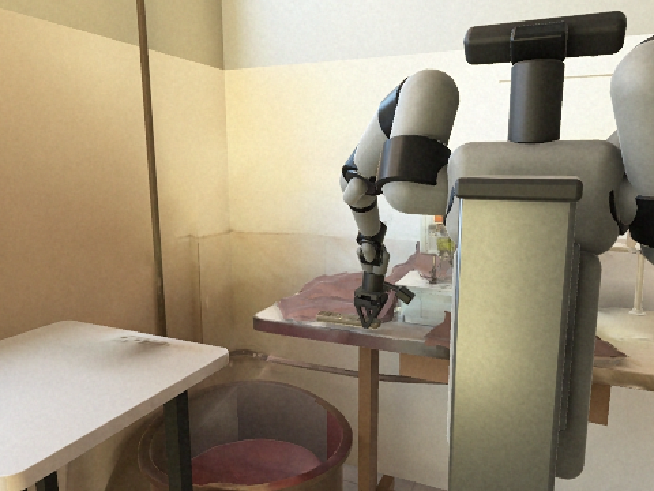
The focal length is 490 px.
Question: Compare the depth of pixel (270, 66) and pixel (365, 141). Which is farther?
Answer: pixel (270, 66)

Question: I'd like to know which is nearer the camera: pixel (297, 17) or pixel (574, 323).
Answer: pixel (574, 323)

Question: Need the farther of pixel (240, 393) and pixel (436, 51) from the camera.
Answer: pixel (240, 393)

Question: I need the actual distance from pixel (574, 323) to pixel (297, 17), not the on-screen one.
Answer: approximately 162 cm

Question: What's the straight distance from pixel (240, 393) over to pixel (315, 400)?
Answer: approximately 33 cm

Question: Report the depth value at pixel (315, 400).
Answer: approximately 181 cm

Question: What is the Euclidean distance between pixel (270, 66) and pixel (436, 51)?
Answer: approximately 65 cm

